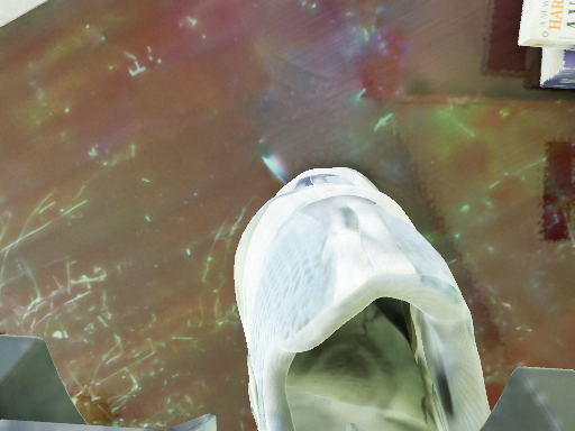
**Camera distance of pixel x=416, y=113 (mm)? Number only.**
340

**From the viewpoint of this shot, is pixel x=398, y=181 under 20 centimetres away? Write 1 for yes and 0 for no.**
0

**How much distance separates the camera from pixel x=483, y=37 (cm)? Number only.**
33.5

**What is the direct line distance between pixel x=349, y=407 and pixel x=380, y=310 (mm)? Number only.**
60

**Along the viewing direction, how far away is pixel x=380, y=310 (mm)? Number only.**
195

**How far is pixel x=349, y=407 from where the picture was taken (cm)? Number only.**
22.4

